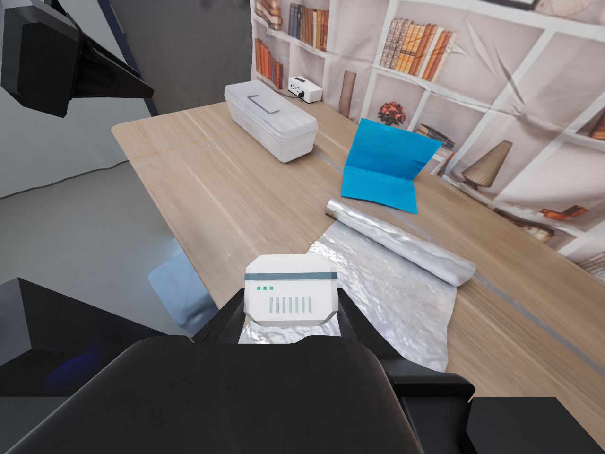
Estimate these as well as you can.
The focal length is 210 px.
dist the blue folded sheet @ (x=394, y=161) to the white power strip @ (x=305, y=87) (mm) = 505
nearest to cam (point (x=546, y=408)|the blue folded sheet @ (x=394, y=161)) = point (x=546, y=408)
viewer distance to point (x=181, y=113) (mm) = 701
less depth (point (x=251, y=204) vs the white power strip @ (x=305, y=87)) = point (x=251, y=204)
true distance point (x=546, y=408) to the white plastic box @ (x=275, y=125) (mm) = 589
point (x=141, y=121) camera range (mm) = 646
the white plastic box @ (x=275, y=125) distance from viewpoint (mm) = 536
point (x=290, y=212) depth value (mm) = 512
